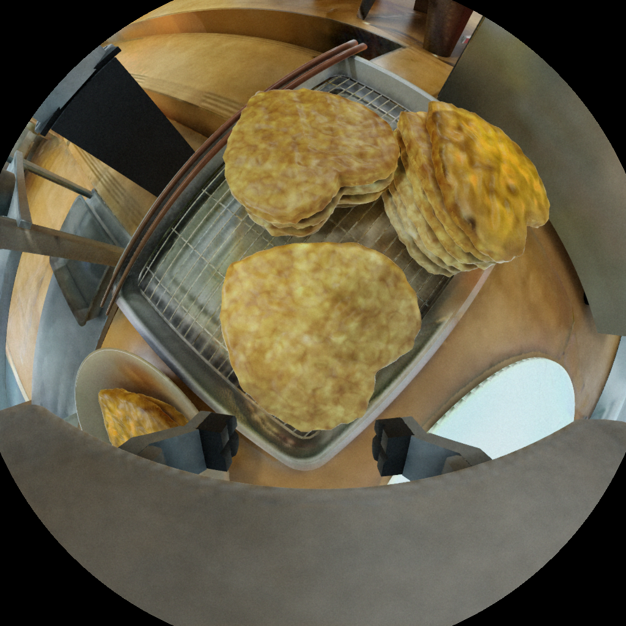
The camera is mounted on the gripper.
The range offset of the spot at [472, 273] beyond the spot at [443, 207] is 59 millimetres.
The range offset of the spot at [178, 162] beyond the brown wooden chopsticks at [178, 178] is 231 millimetres.
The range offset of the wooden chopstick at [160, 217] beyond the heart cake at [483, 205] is 66 millimetres.
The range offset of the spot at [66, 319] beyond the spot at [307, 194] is 340 millimetres.
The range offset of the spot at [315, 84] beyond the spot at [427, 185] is 64 millimetres.
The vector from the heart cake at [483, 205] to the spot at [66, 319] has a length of 992 millimetres.
